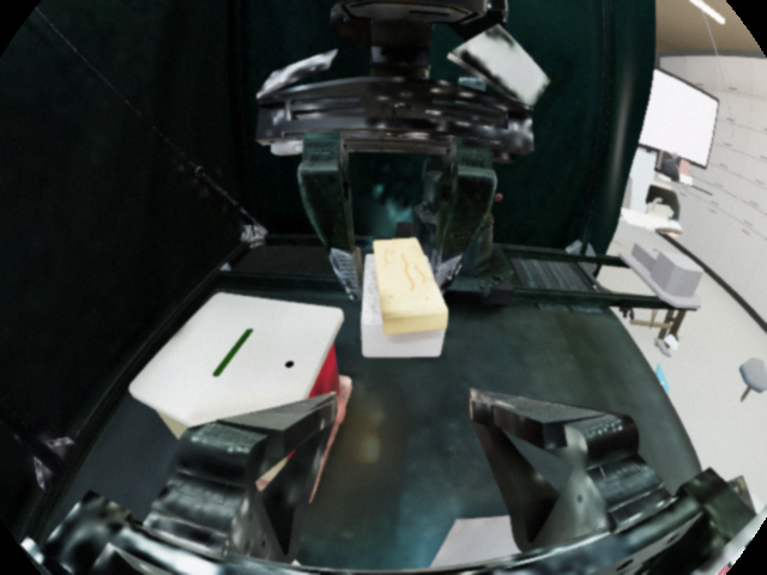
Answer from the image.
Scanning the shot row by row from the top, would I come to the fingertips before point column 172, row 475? yes
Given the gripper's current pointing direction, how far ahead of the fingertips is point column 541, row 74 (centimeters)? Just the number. 4.9
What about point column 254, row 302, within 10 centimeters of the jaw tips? no
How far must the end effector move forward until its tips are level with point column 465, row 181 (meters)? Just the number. 0.038
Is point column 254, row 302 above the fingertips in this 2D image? yes
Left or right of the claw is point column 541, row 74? right
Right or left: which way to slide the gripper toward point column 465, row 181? right
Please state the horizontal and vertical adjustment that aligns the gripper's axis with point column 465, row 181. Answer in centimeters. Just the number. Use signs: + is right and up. (3.2, 8.9)
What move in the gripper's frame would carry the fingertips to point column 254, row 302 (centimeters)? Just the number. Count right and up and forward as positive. (-13.4, -1.1, 16.7)
